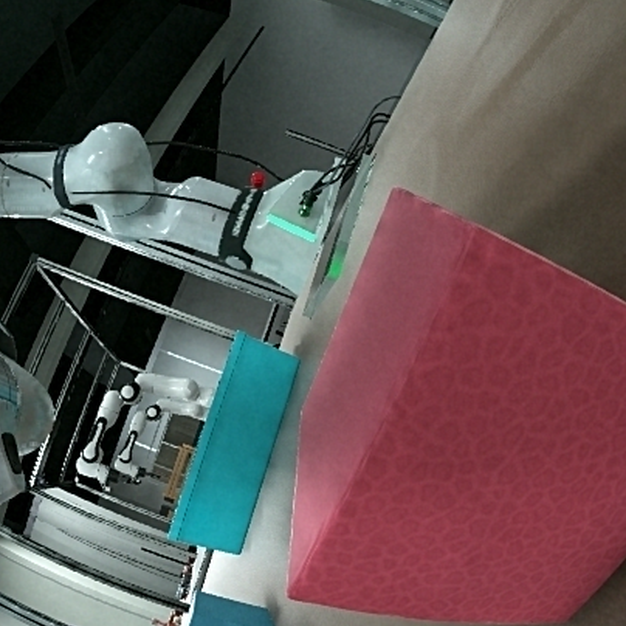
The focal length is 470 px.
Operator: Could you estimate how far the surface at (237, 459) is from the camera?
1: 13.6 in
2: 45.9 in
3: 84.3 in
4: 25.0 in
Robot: 4
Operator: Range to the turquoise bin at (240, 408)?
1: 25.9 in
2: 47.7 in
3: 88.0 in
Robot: 1
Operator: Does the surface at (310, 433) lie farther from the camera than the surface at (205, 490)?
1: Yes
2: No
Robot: 2
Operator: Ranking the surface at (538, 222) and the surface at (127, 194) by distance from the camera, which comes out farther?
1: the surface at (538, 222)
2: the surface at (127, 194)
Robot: 2
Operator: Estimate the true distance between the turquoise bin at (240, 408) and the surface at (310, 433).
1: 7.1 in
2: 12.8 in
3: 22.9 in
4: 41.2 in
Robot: 3
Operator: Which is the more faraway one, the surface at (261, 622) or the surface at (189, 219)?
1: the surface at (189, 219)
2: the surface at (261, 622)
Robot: 1
